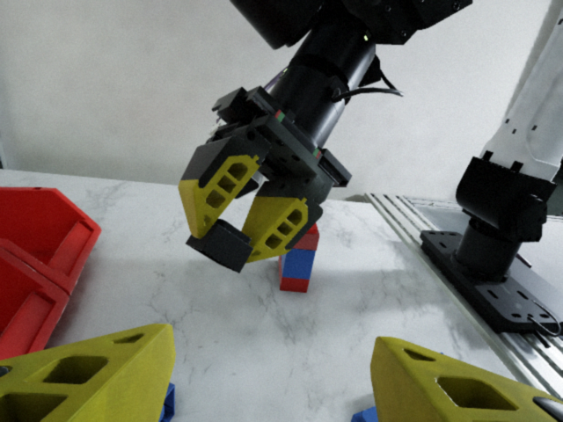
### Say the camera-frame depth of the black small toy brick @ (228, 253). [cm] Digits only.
20.9

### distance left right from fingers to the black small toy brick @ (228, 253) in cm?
left: 3.5

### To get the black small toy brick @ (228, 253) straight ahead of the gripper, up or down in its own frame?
down

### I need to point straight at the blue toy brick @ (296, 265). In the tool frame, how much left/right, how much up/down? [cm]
right: 1.2; down: 12.6

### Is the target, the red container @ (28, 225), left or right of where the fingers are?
left

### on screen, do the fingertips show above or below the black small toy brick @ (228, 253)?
below

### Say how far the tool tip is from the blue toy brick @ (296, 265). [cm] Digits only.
26.7

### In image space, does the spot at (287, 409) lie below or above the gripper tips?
below

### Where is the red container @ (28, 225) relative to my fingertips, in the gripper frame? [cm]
left: 28.2; down: 8.5; forward: 24.2

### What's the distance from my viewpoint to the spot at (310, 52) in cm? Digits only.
24.1

